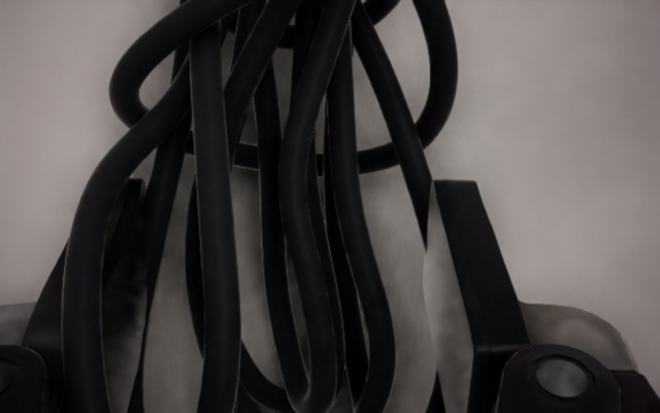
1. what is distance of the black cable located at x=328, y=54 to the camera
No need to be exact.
Roughly 4 inches from the viewpoint.
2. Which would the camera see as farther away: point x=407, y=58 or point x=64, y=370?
Point x=407, y=58 lies farther out.
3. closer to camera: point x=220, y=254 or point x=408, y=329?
Point x=220, y=254 is nearer the lens.
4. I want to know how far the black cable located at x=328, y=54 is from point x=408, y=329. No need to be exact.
Roughly 2 inches.
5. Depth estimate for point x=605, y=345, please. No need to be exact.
Somewhere near 4 inches.
